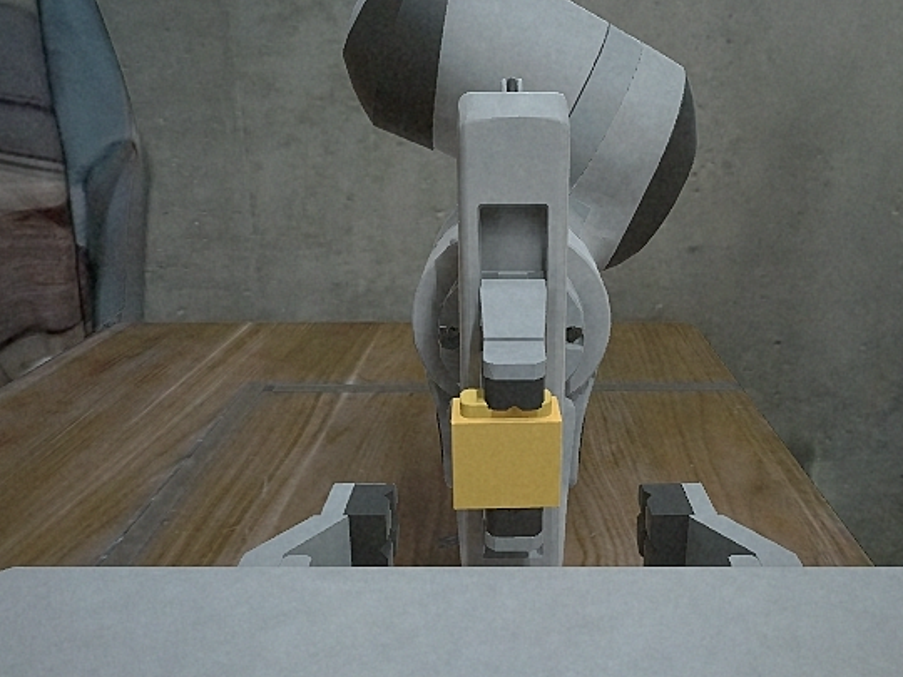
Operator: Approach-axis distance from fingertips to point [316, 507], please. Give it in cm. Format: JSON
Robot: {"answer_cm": 31.9}
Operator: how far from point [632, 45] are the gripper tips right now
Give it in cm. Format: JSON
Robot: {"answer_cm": 26.2}
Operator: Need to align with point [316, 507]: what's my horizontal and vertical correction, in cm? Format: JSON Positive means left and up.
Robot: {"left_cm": 13.9, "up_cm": -18.8}
